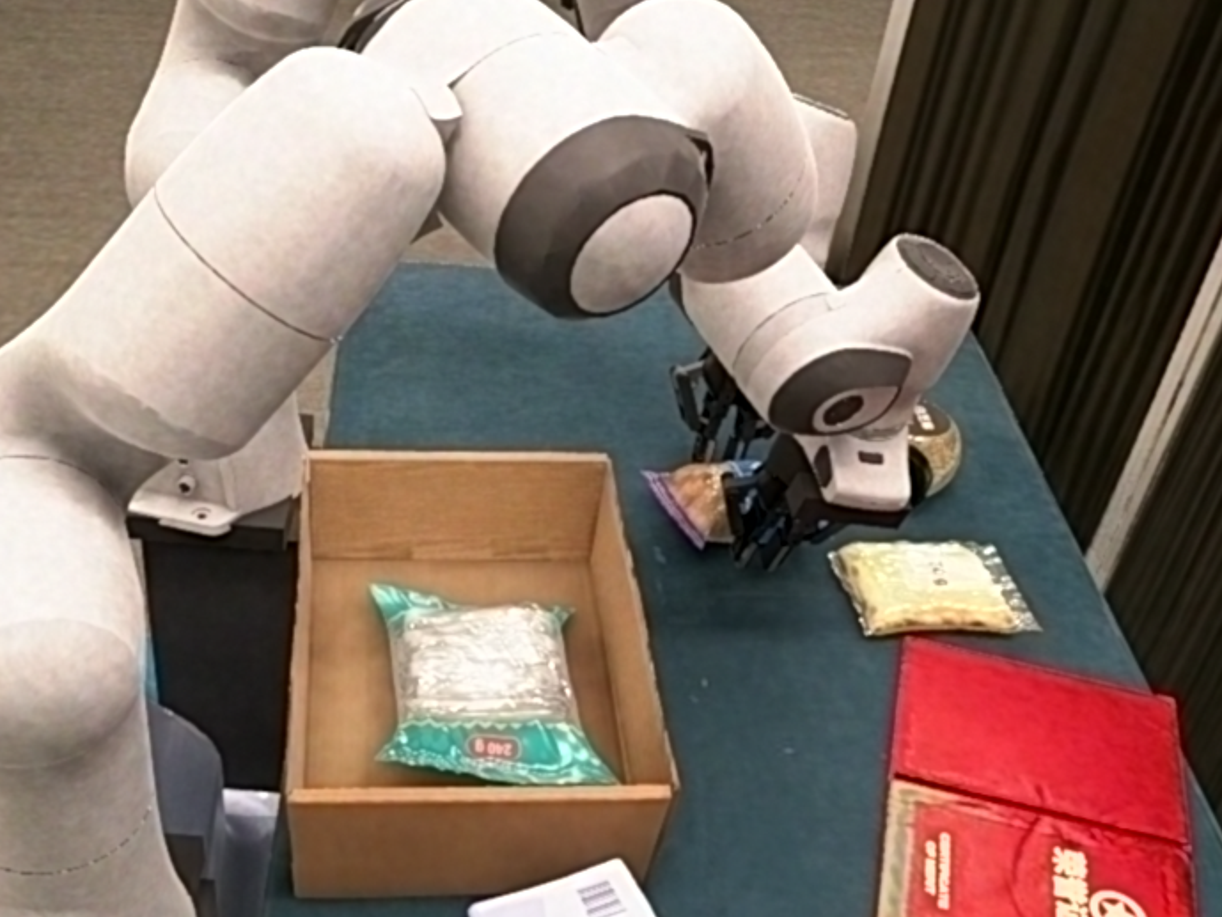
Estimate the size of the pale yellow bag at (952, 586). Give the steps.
Actual span ~ 15.5 cm
Edge pixels: (844, 588), (1014, 586)
Span in the image = sqrt((1014 - 844)**2 + (588 - 586)**2) = 170 px
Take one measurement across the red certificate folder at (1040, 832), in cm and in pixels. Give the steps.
Actual span ~ 22.0 cm
Edge pixels: (888, 796), (1191, 868)
Span in the image = sqrt((1191 - 888)**2 + (868 - 796)**2) = 311 px
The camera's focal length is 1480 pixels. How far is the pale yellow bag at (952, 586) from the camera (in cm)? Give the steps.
Depth = focal length * actual span / span in the image = 1480 * 15.5 / 170 = 134.9 cm
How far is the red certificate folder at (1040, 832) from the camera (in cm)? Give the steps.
Depth = focal length * actual span / span in the image = 1480 * 22.0 / 311 = 104.7 cm
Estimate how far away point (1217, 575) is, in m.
1.71
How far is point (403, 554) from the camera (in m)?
1.28
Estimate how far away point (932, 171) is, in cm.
189.2
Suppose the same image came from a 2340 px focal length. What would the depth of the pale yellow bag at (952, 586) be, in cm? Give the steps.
Depth = focal length * actual span / span in the image = 2340 * 15.5 / 170 = 213.4 cm
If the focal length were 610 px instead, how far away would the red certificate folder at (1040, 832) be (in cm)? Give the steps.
Depth = focal length * actual span / span in the image = 610 * 22.0 / 311 = 43.2 cm
